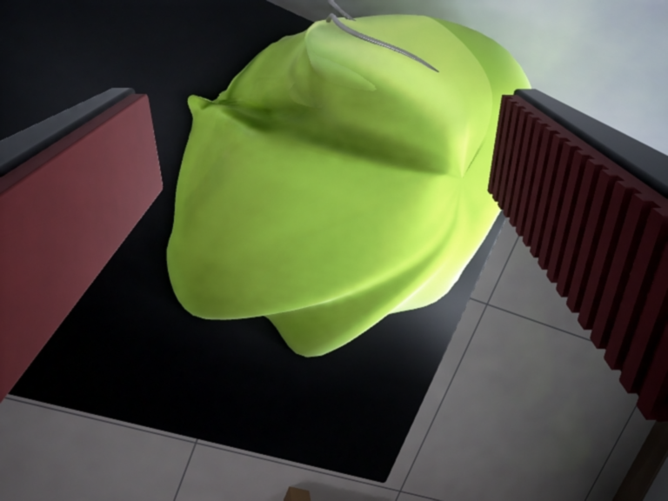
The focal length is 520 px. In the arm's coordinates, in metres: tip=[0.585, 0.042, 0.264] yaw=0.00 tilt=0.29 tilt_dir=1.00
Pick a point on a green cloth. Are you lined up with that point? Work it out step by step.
Green cloth: pixel (321, 234)
Where the gripper would land: (269, 121)
Offset right in the image ~ 0.027 m
Offset up in the image ~ -0.068 m
Image right, in the arm's axes = (cos(yaw), sin(yaw)) = (cos(0.00), sin(0.00)) = (1.000, 0.000)
Image up, in the arm's axes = (-sin(yaw), cos(yaw)) = (0.000, 1.000)
Move = offset right * image right + offset up * image up = 0.027 * (1.000, 0.000) + (-0.068) * (0.000, 1.000) = (0.027, -0.068) m
Goal = tip + move = (0.585, 0.042) + (0.027, -0.068) = (0.612, -0.026) m
Length of the move = sqrt(0.027**2 + (-0.068)**2) = 0.073 m
Lined up (within 0.02 m)? 0.073 >= 0.02, so no
